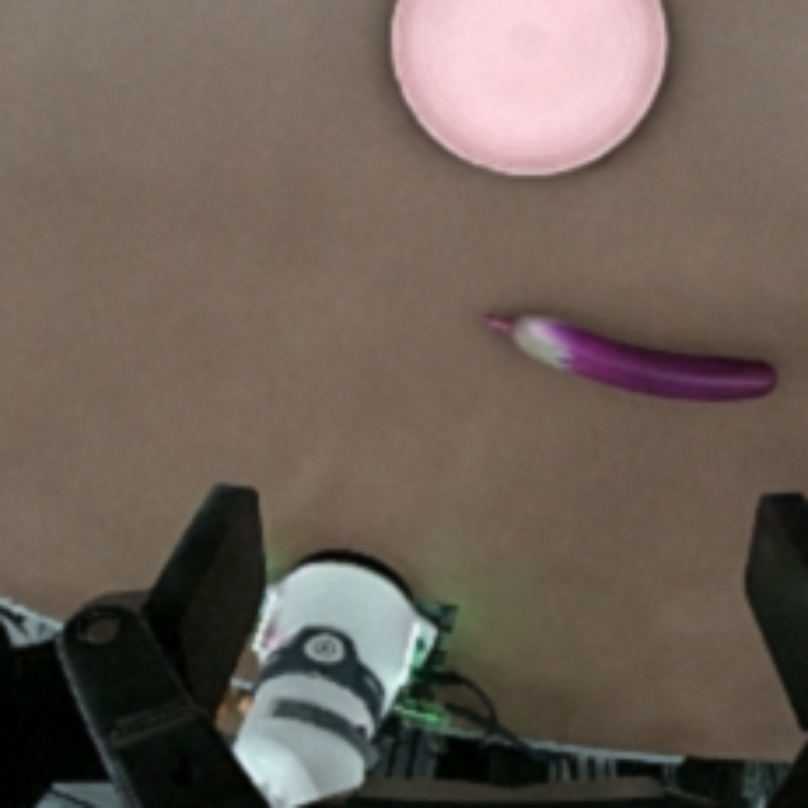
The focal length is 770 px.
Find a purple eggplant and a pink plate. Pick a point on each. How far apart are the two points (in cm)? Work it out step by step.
Purple eggplant: pixel (540, 341), depth: about 60.6 cm
Pink plate: pixel (473, 22), depth: about 55.0 cm
Gap in the image plane: about 24.5 cm
Depth gap = 60.6 - 55.0 = 5.6 cm
Straight-line distance = sqrt(gap in the image plane^2 + depth gap^2) = sqrt(24.5^2 + 5.6^2) = 25.1 cm
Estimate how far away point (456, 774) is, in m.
1.42
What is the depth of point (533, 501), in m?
0.70
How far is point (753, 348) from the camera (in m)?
0.64
